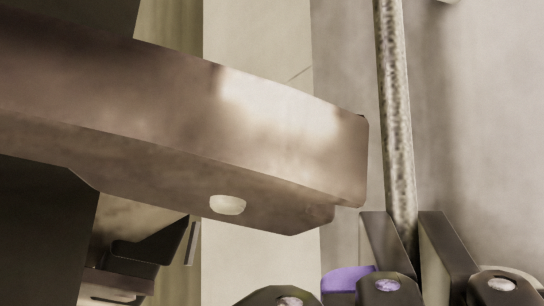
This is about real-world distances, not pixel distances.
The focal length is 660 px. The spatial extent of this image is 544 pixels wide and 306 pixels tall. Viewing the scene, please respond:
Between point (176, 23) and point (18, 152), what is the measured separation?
3.075 ft

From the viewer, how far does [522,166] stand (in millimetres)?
164

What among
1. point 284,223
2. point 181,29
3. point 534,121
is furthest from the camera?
point 181,29

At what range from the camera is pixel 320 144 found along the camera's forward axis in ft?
0.284

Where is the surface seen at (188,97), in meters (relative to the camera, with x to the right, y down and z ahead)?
(-0.010, -0.007, 0.080)

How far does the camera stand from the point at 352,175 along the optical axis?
89mm

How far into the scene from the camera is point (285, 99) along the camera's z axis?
0.280ft

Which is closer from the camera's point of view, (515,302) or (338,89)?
(515,302)

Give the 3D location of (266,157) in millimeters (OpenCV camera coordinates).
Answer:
(-1, 1, 82)

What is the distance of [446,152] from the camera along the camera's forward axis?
18.9cm

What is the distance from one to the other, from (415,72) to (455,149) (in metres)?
0.032

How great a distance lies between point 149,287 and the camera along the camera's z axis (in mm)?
171

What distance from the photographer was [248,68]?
2.465 feet

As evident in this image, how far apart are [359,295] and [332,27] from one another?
152 mm

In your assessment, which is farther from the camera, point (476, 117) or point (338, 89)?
point (338, 89)

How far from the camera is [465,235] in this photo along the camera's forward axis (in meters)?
0.179

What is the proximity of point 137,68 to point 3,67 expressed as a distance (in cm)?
1.5

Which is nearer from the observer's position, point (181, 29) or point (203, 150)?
point (203, 150)

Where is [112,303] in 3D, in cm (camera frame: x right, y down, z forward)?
(-4.9, 4.7, 20.4)

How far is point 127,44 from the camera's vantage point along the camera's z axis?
0.080 m

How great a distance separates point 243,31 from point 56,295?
68.3cm

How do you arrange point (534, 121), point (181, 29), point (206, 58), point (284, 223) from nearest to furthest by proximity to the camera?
point (284, 223)
point (534, 121)
point (206, 58)
point (181, 29)

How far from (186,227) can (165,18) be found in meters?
0.869
